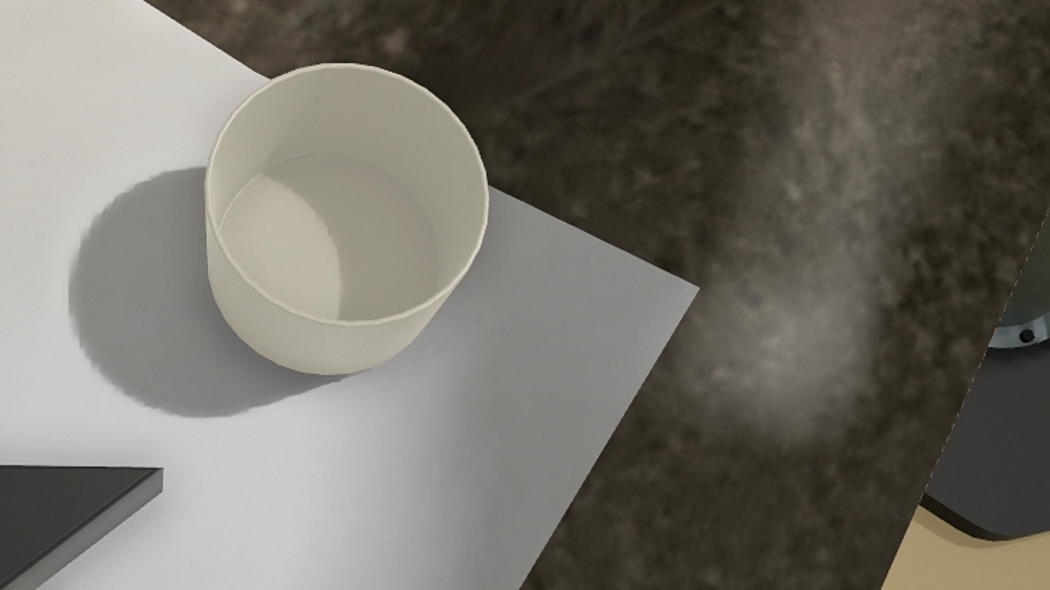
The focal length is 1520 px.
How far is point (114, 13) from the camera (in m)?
0.334
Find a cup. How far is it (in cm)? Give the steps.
Pixel: (371, 217)
Endpoints: (341, 63), (353, 371)
Size in the image = √((353 − 341)² + (371 − 63)²) = 308 px
Real size ≈ 6.2 cm
Distance from the camera = focal length × real size / size in the image = 1520 × 6.2 / 308 = 30.6 cm
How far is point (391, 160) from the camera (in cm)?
32.5
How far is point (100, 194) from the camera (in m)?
0.318
